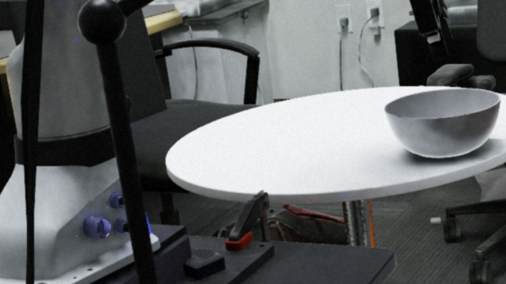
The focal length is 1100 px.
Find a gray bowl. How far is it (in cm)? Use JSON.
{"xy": [440, 127], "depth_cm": 155.1}
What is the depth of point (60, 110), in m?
1.15
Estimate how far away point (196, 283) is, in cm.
122.4
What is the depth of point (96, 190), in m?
1.16
